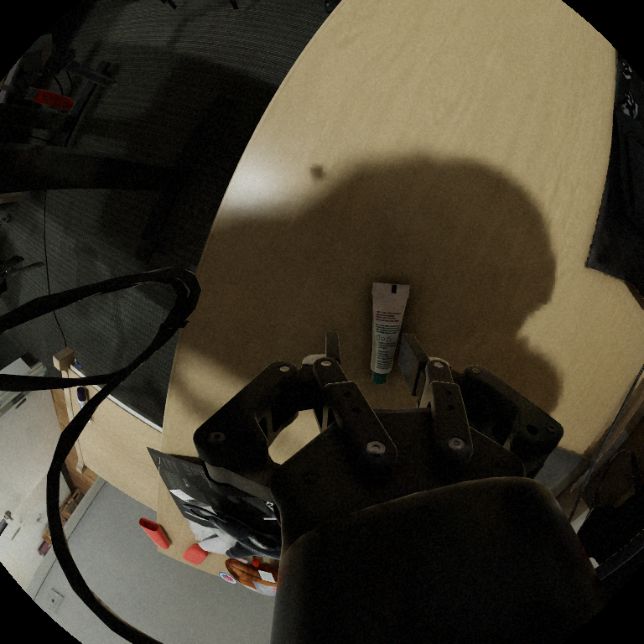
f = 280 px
Measured from the camera, the closer of the black glove at pixel (251, 544) and the small white tube at pixel (383, 329) is the small white tube.
Between the spot at pixel (153, 326) and the spot at pixel (556, 179), the one more in the foreground is the spot at pixel (556, 179).
From where the picture was taken, the spot at pixel (109, 536) is about 74.1 cm away.
The camera is separated from the spot at pixel (377, 209) by 15.6 cm.
Measured from the camera, the spot at pixel (552, 141) is 12.3 cm away.
The spot at pixel (359, 197) is at a depth of 15.4 cm.
The depth of the spot at pixel (153, 262) is 95.0 cm.
